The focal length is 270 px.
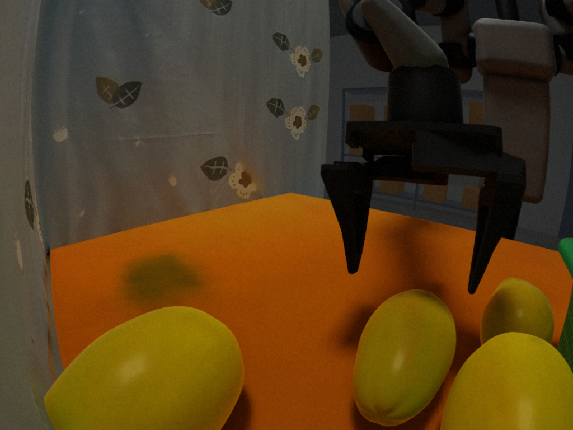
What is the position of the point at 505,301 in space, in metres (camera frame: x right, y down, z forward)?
(0.159, 0.063, 0.144)

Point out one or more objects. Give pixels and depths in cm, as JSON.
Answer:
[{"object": "yellow papaya", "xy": [406, 353], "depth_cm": 11.6}]

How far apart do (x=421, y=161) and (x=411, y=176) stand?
49 millimetres

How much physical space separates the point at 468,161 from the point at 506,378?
11.3 cm

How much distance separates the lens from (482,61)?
0.407 meters

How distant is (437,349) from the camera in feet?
0.388

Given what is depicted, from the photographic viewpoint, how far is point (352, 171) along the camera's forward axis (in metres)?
0.172

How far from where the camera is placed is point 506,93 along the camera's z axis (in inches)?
16.04

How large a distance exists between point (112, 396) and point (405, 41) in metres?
0.244

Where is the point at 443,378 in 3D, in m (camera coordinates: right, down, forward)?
(0.088, 0.092, 0.115)

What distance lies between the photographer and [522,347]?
82 millimetres

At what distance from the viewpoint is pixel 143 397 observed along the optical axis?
0.076 metres

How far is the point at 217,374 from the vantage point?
0.106m

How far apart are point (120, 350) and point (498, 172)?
0.204m

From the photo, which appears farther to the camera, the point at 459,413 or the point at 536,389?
the point at 459,413

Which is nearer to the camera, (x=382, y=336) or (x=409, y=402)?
(x=409, y=402)

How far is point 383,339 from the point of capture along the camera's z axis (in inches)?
5.20

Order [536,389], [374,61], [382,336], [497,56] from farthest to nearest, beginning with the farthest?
[497,56] > [374,61] > [382,336] > [536,389]
